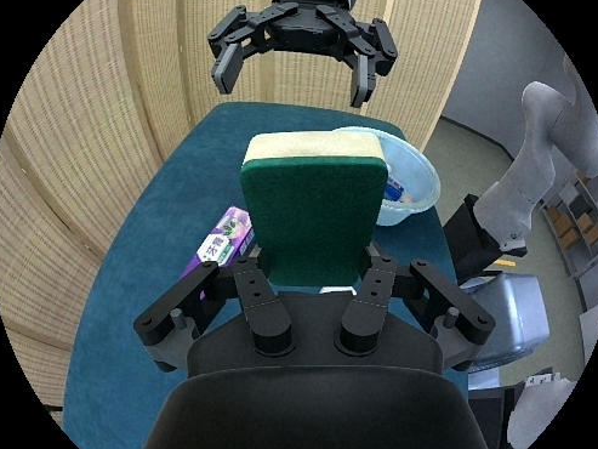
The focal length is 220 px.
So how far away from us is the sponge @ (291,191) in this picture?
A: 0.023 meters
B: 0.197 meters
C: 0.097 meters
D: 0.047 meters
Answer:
C
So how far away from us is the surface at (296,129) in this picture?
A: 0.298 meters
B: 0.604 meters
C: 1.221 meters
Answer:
B
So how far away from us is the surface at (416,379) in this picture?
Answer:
0.023 meters.
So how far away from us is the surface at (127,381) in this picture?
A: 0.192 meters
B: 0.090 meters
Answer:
A
